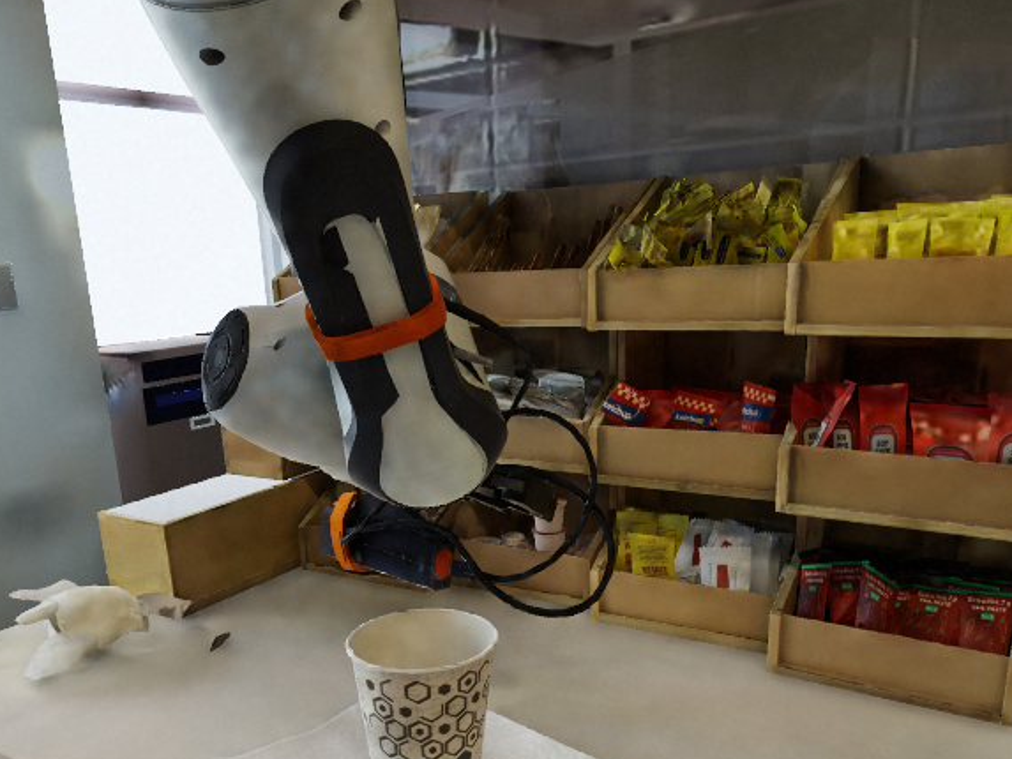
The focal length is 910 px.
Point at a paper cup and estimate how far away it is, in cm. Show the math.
Pixel: (433, 699)
Opposite edges: (364, 722), (485, 722)
Apparent size = 485 - 364 = 121 px
True size: about 7.0 cm
Distance from the camera = focal length * true size / apparent size = 910 * 7.0 / 121 = 52.6 cm
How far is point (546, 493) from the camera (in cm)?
76.4
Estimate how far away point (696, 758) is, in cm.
60.2
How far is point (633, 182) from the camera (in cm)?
87.0
